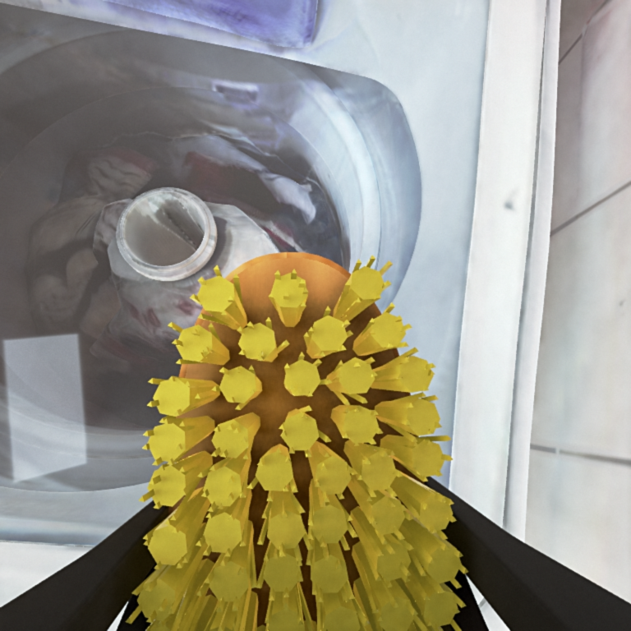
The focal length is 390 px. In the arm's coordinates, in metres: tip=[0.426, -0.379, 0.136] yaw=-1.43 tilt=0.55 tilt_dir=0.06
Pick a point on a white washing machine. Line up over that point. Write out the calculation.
White washing machine: at (537, 224)
Where the gripper would land: (287, 446)
Gap right in the picture: about 0.163 m
Gap up in the picture: about 0.140 m
Picture right, in the arm's axes = (cos(yaw), sin(yaw)) = (cos(-1.43), sin(-1.43)) = (0.140, -0.990)
Picture up, in the arm's axes = (-sin(yaw), cos(yaw)) = (0.990, 0.140)
Move = gap right * picture right + gap up * picture up = 0.163 * (0.140, -0.990) + 0.140 * (0.990, 0.140) = (0.161, -0.142) m
Goal = tip + move = (0.426, -0.379) + (0.161, -0.142) = (0.587, -0.521) m
Distance to move = sqrt(0.161^2 + (-0.142)^2) = 0.215 m
Lined up to begin with (within 0.02 m)? 0.215 >= 0.02, so no
